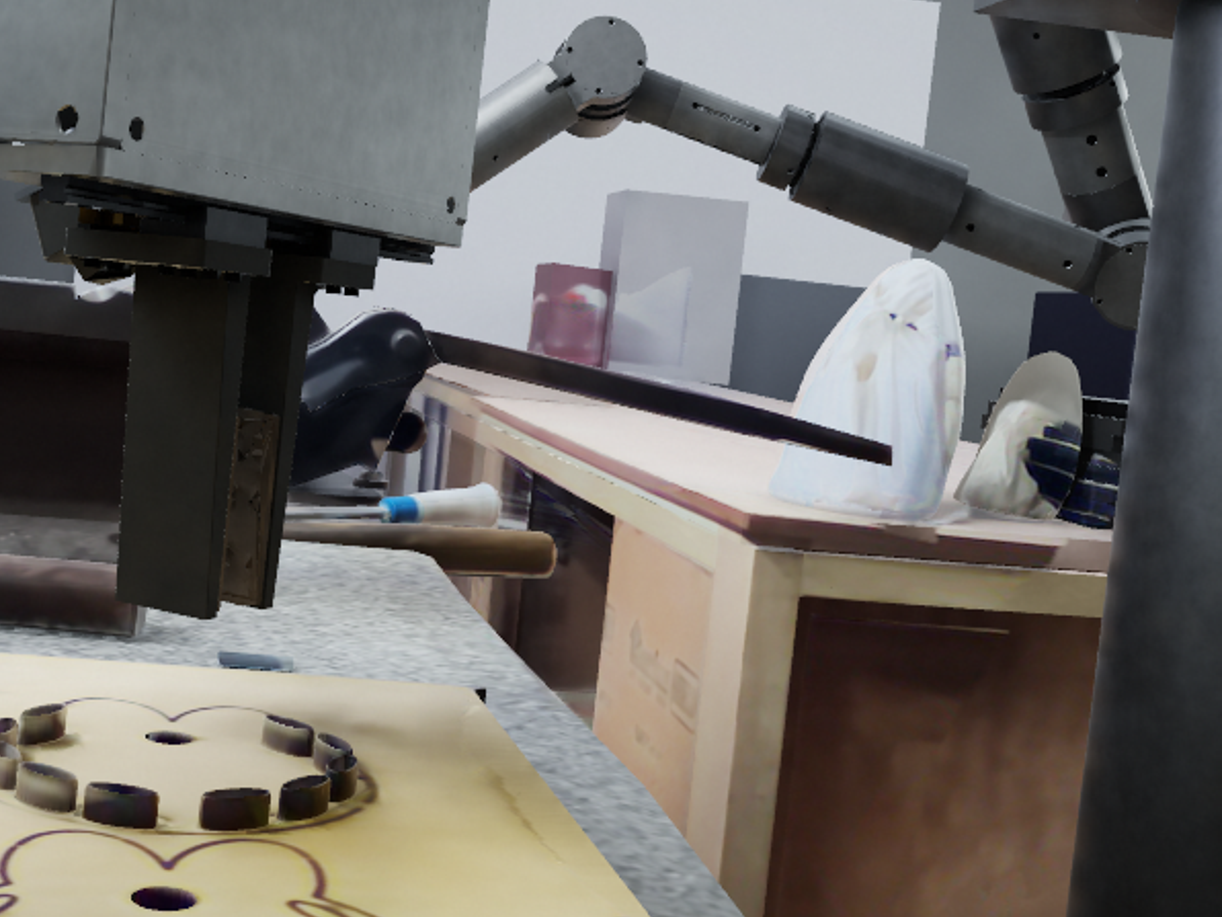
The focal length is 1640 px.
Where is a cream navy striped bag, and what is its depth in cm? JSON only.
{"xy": [1044, 446], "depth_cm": 182.1}
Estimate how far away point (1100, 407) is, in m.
1.825
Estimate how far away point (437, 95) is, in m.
0.412
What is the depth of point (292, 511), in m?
1.026
